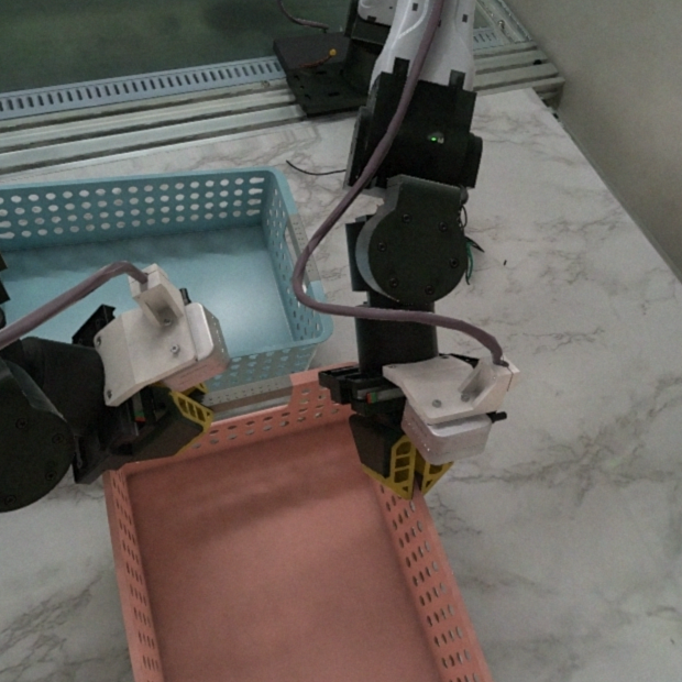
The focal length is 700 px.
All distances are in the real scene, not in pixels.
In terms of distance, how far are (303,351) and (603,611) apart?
1.166 feet

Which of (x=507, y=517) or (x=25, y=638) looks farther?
(x=507, y=517)

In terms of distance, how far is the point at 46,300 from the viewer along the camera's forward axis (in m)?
0.678

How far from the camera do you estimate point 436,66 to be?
17.97 inches

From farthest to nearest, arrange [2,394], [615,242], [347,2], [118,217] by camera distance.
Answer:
[347,2], [615,242], [118,217], [2,394]

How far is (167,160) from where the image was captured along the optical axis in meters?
0.801

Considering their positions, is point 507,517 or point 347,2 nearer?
point 507,517

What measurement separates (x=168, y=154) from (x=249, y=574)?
19.32 inches

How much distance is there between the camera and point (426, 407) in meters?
0.419

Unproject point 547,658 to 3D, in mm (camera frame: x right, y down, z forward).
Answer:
(176, 271, 602)

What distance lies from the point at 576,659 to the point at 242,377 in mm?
381

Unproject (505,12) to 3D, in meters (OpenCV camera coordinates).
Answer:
(0.255, -0.509, 1.089)

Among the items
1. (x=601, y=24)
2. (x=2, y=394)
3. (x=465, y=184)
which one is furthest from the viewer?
(x=601, y=24)

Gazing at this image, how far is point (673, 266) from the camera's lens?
92.8cm

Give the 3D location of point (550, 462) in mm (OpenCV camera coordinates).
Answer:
(207, 120, 698)

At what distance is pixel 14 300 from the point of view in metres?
0.671

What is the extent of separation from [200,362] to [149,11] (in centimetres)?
69.8

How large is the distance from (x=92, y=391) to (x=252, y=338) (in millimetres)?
280

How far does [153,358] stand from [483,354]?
0.422m

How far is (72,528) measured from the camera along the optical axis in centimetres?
58.1

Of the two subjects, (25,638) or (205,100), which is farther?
(205,100)

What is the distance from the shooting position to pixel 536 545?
2.137 ft

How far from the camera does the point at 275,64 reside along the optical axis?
36.95 inches
